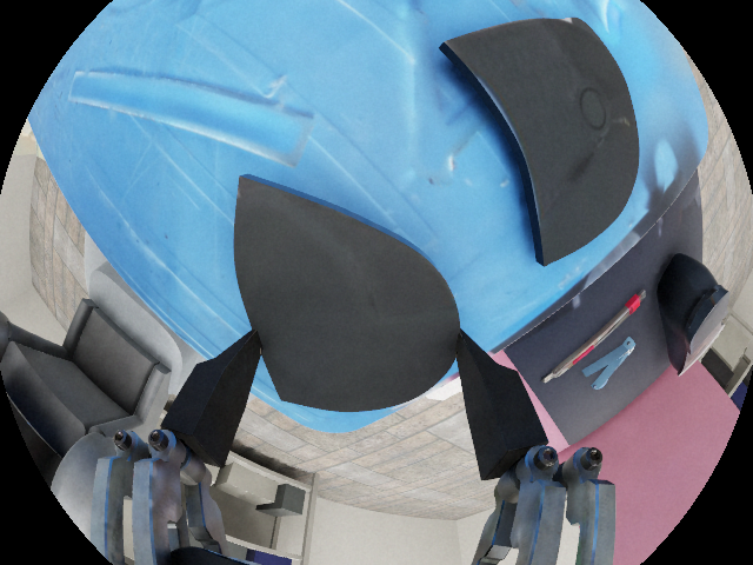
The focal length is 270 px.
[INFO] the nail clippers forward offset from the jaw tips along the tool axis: 5 centimeters
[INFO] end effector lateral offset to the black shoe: Right: 28 centimeters
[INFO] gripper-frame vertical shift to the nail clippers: Down: 10 centimeters
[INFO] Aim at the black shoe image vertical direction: Down
